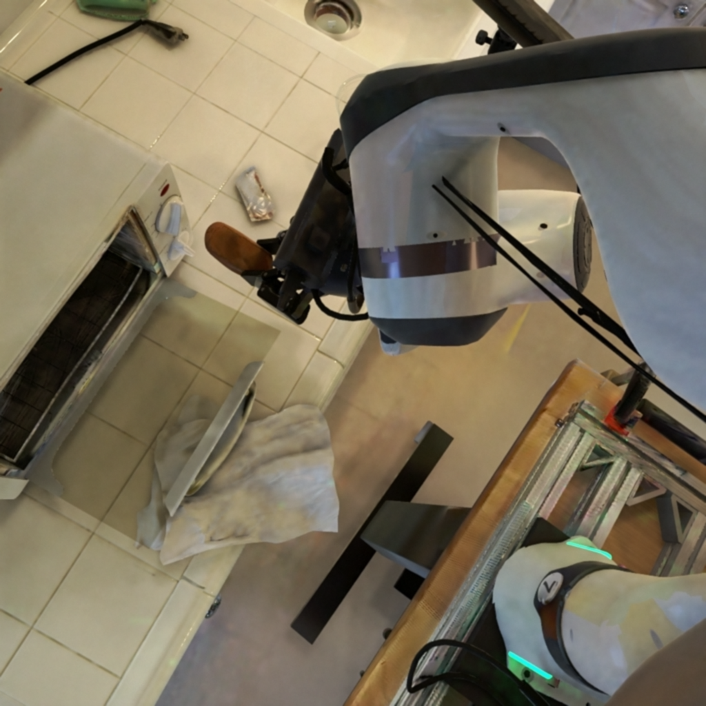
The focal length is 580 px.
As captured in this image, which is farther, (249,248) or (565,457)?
(565,457)

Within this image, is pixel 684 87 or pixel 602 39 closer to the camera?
pixel 684 87

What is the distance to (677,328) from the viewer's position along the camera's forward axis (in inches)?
7.19

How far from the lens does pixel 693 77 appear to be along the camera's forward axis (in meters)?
0.19

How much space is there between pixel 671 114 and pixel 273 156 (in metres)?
0.69

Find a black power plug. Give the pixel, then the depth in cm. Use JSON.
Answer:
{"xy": [175, 32], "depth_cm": 81.2}

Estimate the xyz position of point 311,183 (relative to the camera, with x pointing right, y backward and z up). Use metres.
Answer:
(-0.034, -0.465, 0.136)

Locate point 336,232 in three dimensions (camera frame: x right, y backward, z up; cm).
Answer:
(-1.3, -46.1, 9.7)

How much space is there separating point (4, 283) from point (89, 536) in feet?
1.00

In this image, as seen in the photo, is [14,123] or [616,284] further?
[14,123]

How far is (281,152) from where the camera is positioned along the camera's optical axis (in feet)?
2.67

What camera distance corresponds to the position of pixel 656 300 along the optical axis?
7.41 inches

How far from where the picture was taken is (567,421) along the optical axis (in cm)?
79.4

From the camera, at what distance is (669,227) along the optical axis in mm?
181

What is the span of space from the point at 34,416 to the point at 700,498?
84.0 cm

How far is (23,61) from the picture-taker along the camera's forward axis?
0.79 metres

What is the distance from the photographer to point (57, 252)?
52.8 cm

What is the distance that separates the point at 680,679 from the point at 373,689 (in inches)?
17.34
